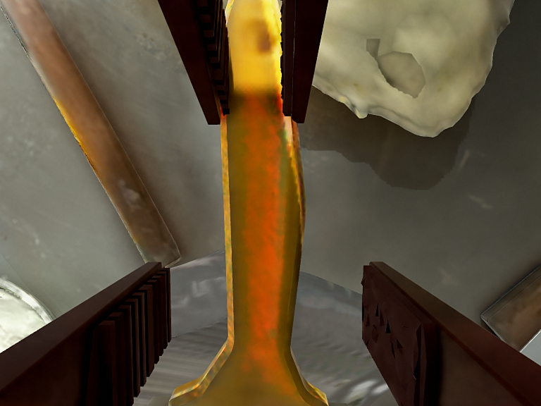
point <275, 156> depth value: 11.4 centimetres
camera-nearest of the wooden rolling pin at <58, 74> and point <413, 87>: Point <413, 87>
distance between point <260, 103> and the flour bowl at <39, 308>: 26.8 centimetres
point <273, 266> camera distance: 11.6 centimetres
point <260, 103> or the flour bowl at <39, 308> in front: Point <260, 103>
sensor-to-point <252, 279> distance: 11.6 centimetres
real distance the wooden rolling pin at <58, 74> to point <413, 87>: 25.4 centimetres
